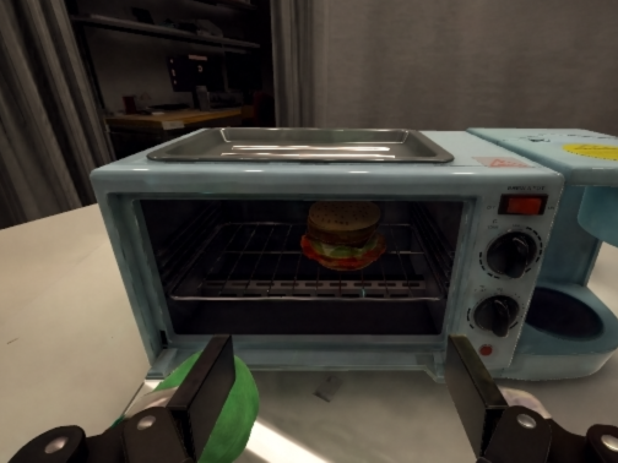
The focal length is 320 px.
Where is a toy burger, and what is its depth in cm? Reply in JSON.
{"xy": [354, 237], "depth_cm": 28.7}
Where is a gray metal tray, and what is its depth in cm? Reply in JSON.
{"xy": [405, 147], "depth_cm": 33.5}
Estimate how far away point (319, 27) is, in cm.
108.6
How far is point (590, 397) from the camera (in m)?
0.29
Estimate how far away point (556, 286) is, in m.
0.37
